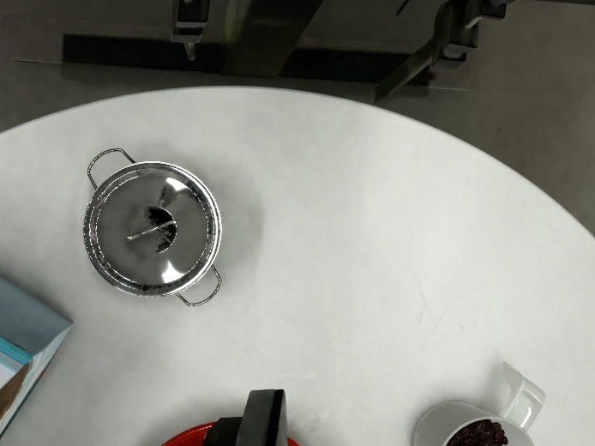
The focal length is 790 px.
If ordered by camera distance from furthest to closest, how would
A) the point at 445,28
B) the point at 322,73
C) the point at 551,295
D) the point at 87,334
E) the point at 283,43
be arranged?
the point at 322,73 → the point at 283,43 → the point at 551,295 → the point at 87,334 → the point at 445,28

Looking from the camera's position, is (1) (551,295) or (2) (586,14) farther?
(2) (586,14)

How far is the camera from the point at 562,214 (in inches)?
27.42

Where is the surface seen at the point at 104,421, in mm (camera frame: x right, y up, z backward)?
(-156, -161, -640)

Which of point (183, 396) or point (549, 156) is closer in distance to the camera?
point (183, 396)

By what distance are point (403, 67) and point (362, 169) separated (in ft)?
0.441

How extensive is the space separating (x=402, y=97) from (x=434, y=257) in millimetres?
793

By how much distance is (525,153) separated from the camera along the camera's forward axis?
1.460 meters

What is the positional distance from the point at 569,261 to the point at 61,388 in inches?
17.58

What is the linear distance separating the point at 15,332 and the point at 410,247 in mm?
329

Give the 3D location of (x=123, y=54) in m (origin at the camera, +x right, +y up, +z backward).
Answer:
(-0.283, 0.274, -1.292)

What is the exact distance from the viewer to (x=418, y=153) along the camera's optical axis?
2.220 ft

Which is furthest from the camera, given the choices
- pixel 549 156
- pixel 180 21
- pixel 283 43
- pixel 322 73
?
pixel 549 156

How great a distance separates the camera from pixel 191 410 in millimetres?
651

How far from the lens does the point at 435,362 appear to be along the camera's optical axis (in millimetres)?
681

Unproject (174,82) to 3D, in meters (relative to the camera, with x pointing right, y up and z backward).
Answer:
(-0.212, 0.242, -1.369)

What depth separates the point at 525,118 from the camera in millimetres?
1459

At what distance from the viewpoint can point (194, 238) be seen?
1.916 feet

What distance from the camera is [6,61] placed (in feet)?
4.364

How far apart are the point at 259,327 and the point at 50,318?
0.547 ft

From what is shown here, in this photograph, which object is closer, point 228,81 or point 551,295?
point 551,295

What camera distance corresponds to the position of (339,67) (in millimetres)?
1341

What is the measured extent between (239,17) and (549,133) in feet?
2.513
